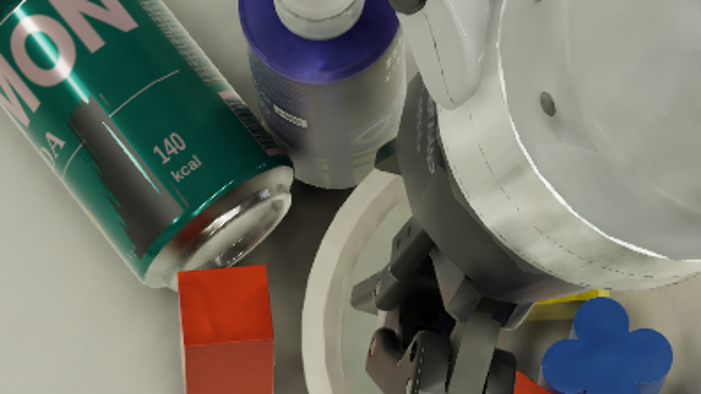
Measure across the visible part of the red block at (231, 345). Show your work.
Real size ≈ 2.9 cm
Edge pixels: (182, 350), (273, 342)
Size in pixels = √((273 - 182)² + (350 - 342)²) = 91 px
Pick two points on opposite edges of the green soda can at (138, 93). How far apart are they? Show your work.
Real size ≈ 6.4 cm
Edge pixels: (48, 165), (198, 46)
Size in pixels = √((198 - 48)² + (165 - 46)²) = 191 px
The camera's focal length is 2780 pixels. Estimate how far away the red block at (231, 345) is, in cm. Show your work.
Distance = focal length · real size / size in pixels = 2780 · 2.9 / 91 = 88.6 cm
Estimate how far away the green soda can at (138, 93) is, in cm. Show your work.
Distance = focal length · real size / size in pixels = 2780 · 6.4 / 191 = 93.2 cm
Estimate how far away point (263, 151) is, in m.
0.925
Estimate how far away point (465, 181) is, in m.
0.633
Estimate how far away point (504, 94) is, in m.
0.598
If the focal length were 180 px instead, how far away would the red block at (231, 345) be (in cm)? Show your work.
Distance = focal length · real size / size in pixels = 180 · 2.9 / 91 = 5.7 cm
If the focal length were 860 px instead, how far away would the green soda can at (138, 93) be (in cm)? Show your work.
Distance = focal length · real size / size in pixels = 860 · 6.4 / 191 = 28.8 cm
